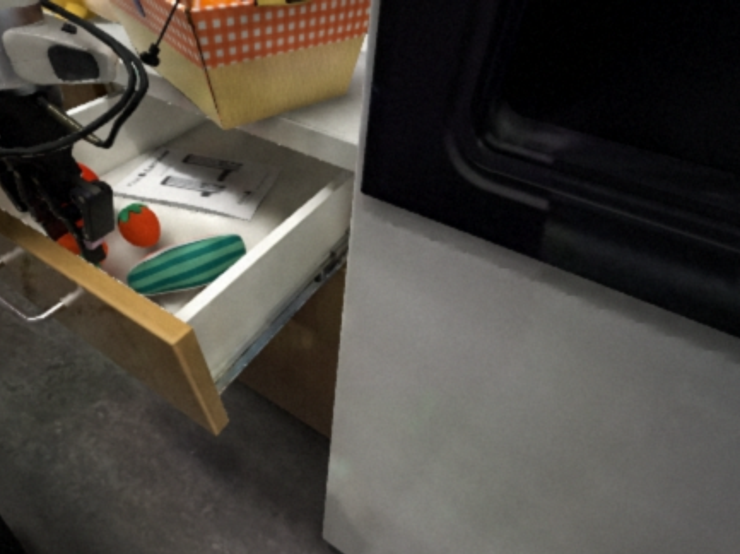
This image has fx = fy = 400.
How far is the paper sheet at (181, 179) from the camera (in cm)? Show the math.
True size ≈ 21.1 cm
Edge pixels: (133, 171), (266, 194)
Size in the image = √((266 − 133)² + (194 − 171)²) = 135 px
Depth = focal length × true size ÷ size in the image = 400 × 21.1 ÷ 135 = 62.5 cm
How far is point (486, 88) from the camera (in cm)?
15.2
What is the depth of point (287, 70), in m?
0.36
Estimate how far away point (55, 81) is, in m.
0.30
